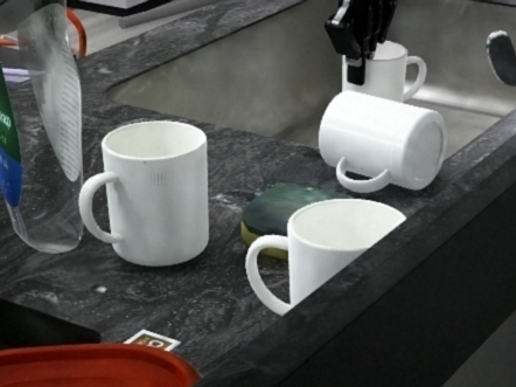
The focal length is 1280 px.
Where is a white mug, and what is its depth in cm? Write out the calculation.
Location: (139, 185)
Endpoints: (144, 121), (144, 265)
Size in the image = 265 − 121 = 144 px
True size ≈ 11.2 cm
Depth = focal length × true size / size in the image = 1280 × 11.2 / 144 = 99.6 cm
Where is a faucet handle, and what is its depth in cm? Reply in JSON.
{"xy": [497, 60], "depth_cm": 111.9}
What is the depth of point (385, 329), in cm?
71.2
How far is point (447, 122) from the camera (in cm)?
161.6
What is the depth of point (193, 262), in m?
0.96
